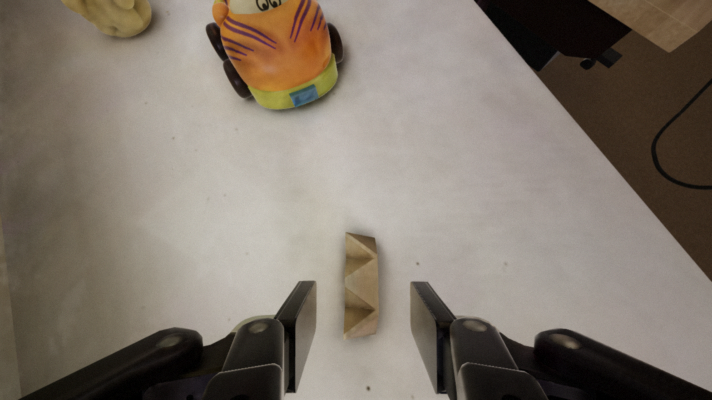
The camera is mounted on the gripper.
Along the approach direction, how far must the gripper still advance to reach the orange toy car (centimeters)? Roughly is fine. Tell me briefly. -> 8 cm along the approach axis.
Estimate how much forward motion is left before the fingertips come level with the spot at (x=275, y=34). In centimeters, please. Roughly is fine. Tell me briefly. -> 7 cm forward.
How far off are the gripper fingertips from the spot at (x=79, y=305) (centimeters)? Roughly is fine. Tell me briefly. -> 21 cm from the fingertips.
If I wanted my jaws lined up with the orange toy car, how far would I slide sideways (centimeters)? Roughly is fine. Tell me briefly. -> I'd say 6 cm left.
Must the jaws be moved left so they line up with the spot at (x=214, y=251)? Answer yes or no. -> yes
